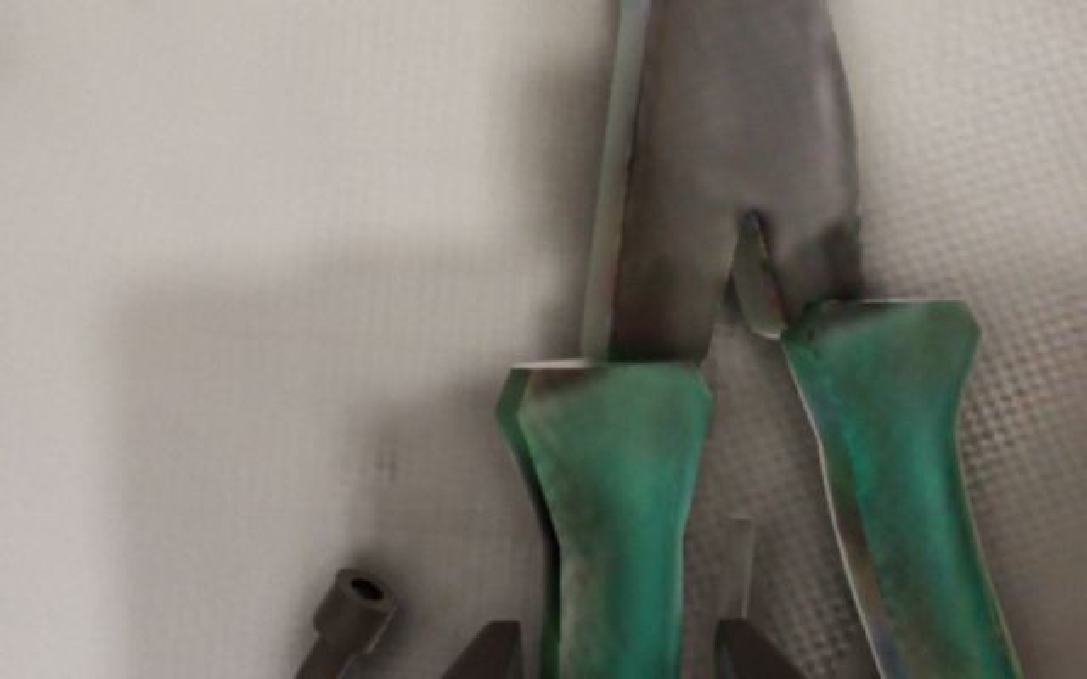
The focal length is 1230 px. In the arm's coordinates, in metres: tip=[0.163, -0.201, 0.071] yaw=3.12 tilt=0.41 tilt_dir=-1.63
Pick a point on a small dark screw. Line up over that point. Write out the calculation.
Small dark screw: at (347, 634)
Going straight down, the gripper lands at: (613, 616)
Error right in the picture: about -0.028 m
Error up in the picture: about 0.000 m
Picture right, in the arm's axes = (cos(yaw), sin(yaw)) = (cos(3.12), sin(3.12)) = (-1.000, 0.022)
Picture up, in the arm's axes = (-sin(yaw), cos(yaw)) = (-0.022, -1.000)
Move = error right * picture right + error up * picture up = -0.028 * (-1.000, 0.022) + 0.000 * (-0.022, -1.000) = (0.028, -0.001) m
Goal = tip + move = (0.163, -0.201) + (0.028, -0.001) = (0.191, -0.202) m
Distance to move = sqrt(0.028^2 + (-0.001)^2) = 0.028 m
Lined up before moving (within 0.02 m)? 0.028 >= 0.02, so no
